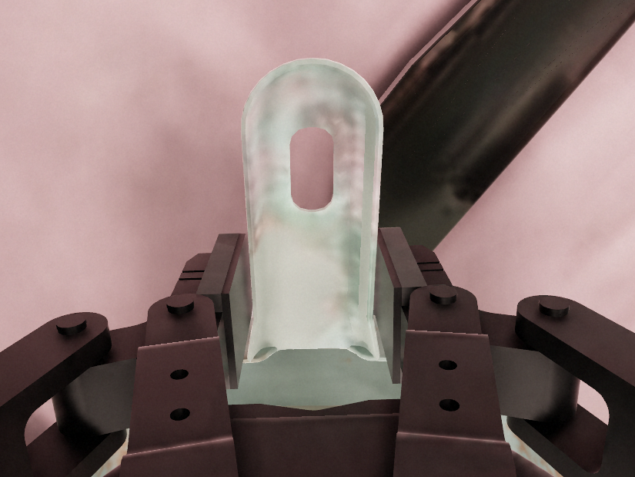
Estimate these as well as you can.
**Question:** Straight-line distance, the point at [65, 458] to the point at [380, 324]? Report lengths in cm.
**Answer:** 7.3cm

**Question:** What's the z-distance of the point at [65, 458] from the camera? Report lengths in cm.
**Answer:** 10.7cm

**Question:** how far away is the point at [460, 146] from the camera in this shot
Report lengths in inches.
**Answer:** 8.5in

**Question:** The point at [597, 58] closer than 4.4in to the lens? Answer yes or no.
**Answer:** No

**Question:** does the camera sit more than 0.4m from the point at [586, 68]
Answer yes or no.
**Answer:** No

